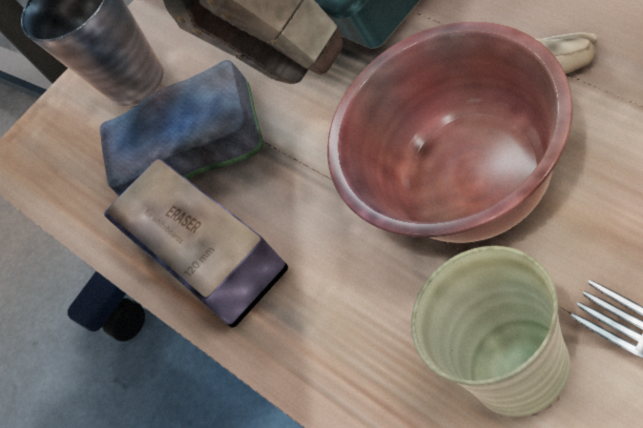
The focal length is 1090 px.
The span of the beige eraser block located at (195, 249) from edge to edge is 56 mm.
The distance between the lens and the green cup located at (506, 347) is 652 mm.
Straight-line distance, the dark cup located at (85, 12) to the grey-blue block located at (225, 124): 174 mm.
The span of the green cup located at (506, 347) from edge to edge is 99 mm.
